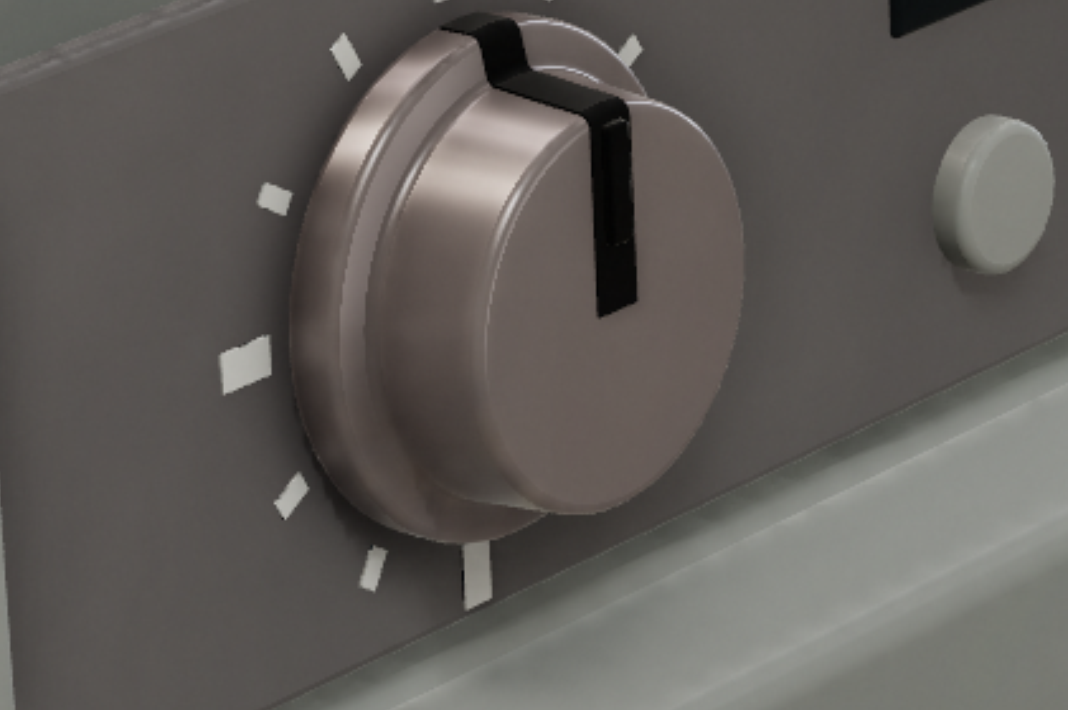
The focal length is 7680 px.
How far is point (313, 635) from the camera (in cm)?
70.4
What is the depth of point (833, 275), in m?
0.753
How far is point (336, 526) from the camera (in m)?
0.704
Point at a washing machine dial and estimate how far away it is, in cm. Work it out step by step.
Location: (566, 267)
Edges: (453, 542), (582, 27)
Apparent size = √((582 − 453)² + (542 − 27)²) = 531 px
Actual size ≈ 4.9 cm
Distance from the camera = focal length × actual size ÷ apparent size = 7680 × 4.9 ÷ 531 = 70.9 cm
